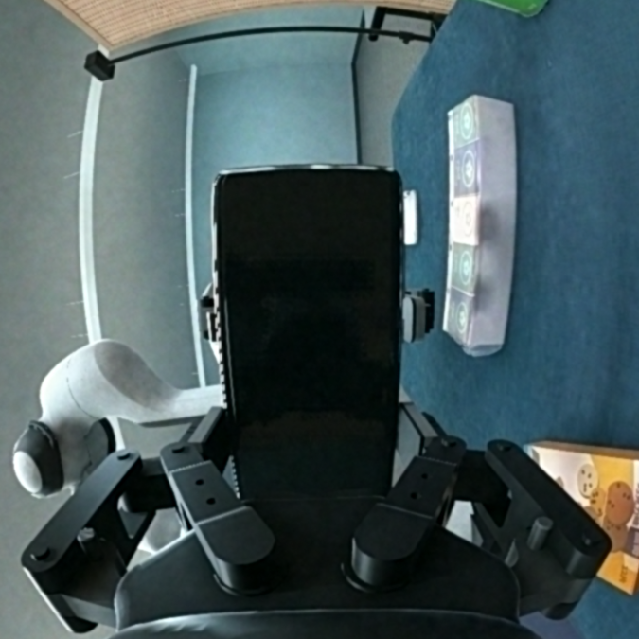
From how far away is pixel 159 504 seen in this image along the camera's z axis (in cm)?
9.2

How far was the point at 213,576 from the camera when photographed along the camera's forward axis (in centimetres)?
5.0

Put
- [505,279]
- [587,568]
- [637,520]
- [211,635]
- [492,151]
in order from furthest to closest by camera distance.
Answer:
1. [505,279]
2. [492,151]
3. [637,520]
4. [587,568]
5. [211,635]

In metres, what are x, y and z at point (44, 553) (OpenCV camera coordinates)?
(-0.061, 0.047, 0.044)

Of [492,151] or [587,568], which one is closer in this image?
[587,568]

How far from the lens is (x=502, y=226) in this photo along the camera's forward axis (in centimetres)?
31.6

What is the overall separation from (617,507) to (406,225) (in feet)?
2.18

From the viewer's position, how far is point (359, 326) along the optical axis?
0.430 ft

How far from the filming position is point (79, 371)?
0.38 meters

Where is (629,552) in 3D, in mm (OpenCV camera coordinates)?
(191, 130, 110)

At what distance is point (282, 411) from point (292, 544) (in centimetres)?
7.6

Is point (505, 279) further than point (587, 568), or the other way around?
point (505, 279)

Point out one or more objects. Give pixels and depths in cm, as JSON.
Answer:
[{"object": "smartphone", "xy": [327, 405], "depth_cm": 13.5}]

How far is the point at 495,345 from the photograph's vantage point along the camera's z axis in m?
0.35

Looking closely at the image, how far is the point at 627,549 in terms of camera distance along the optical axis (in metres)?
0.11

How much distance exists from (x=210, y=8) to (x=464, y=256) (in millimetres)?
1328

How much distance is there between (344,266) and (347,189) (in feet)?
0.10

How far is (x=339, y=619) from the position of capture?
21mm
